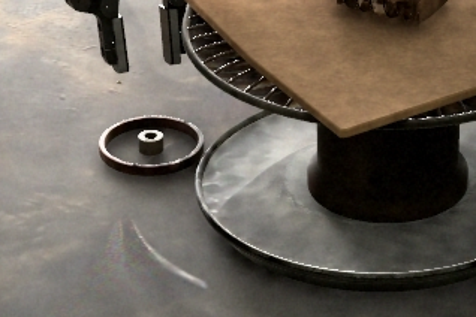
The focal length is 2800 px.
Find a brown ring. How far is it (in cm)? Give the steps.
Pixel: (139, 168)
Opposite edges: (98, 145), (203, 145)
Span in pixels = 203 − 98 = 105 px
True span ≈ 6.9 cm
Distance = focal length × true span / span in pixels = 2800 × 6.9 / 105 = 184.0 cm
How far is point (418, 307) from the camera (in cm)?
167.9
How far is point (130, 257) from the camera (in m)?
1.75
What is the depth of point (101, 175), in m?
1.84
